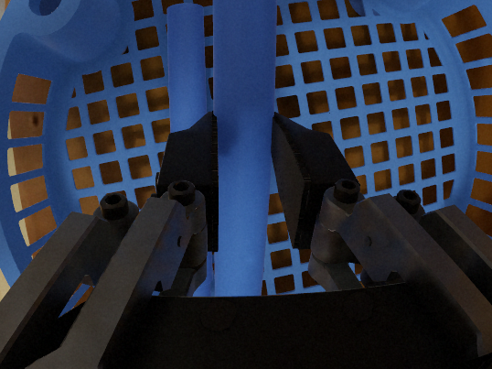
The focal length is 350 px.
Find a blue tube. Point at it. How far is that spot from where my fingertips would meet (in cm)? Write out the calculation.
Where the fingertips would meet: pixel (241, 117), depth ~ 13.2 cm
Blue tube: pixel (232, 88), depth ~ 11.0 cm
Ahead = object depth - fingertip depth = 11.0 - 13.2 = -2.2 cm
Right of the fingertips ~ -0.5 cm
Down from the fingertips ~ -0.7 cm
Straight-line distance = sqrt(ahead**2 + right**2 + down**2) = sqrt((-2.2)**2 + (-0.5)**2 + (-0.7)**2) = 2.4 cm
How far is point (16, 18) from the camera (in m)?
0.146
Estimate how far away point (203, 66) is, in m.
0.192
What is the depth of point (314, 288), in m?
0.226
